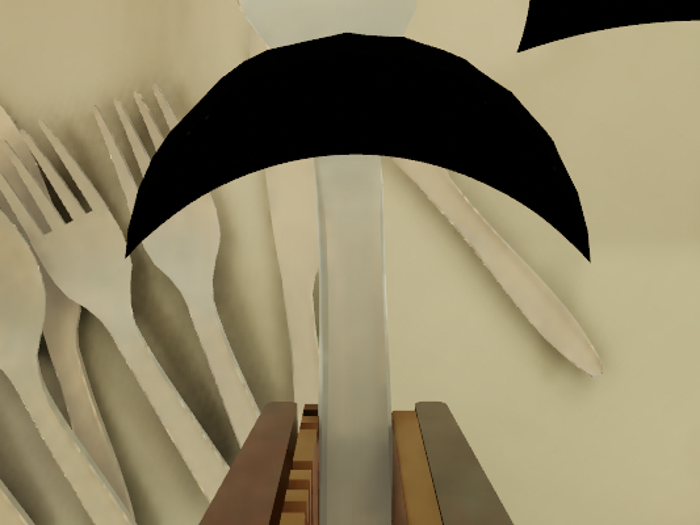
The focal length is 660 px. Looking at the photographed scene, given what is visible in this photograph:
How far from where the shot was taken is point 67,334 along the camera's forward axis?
20.2cm

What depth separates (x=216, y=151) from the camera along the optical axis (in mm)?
18

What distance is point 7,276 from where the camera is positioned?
0.20 m

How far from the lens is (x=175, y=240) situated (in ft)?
0.65

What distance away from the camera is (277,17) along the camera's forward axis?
0.244 ft

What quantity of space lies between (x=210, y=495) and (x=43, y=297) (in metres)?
0.08

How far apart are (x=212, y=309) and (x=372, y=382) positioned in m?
0.12

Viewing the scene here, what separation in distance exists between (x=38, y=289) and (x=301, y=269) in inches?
3.02

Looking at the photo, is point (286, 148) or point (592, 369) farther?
point (592, 369)

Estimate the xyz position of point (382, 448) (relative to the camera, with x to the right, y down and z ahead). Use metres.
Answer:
(0.004, 0.022, 0.080)

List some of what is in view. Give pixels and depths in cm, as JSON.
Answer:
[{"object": "beige fork", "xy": [87, 256], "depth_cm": 19.8}]

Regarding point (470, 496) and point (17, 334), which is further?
point (17, 334)

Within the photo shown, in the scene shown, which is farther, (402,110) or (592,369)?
(592,369)

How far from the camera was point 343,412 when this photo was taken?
0.255 ft

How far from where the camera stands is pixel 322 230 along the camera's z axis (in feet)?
0.24

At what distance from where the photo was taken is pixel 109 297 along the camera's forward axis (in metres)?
0.20

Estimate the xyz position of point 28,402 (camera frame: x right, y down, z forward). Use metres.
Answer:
(-0.093, 0.041, 0.193)

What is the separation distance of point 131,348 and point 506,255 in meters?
0.11
